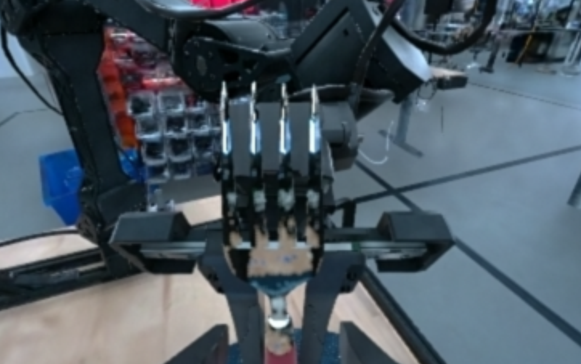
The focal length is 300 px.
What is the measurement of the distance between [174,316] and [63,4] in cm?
41.2

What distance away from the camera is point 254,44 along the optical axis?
208mm

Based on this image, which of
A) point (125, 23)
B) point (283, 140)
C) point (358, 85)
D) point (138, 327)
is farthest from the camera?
point (138, 327)

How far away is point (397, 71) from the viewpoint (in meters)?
0.15

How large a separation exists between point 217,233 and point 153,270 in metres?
0.07

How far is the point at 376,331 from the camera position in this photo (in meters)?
0.42

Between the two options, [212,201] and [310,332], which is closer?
[310,332]

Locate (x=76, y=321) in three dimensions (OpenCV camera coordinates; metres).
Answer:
(-0.306, 0.199, 0.443)

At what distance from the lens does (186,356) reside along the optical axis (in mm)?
80

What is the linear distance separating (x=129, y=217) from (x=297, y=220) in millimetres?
90

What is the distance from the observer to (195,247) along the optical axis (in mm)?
175

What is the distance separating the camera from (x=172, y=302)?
1.528ft

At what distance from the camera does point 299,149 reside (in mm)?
117

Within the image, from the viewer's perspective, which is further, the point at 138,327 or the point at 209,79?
the point at 138,327

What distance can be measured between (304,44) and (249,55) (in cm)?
3.5

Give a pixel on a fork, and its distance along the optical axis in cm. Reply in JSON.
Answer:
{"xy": [252, 262], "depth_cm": 7.7}

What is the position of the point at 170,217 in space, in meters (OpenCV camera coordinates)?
(-0.063, 0.018, 0.159)

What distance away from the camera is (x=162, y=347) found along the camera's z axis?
40.7cm
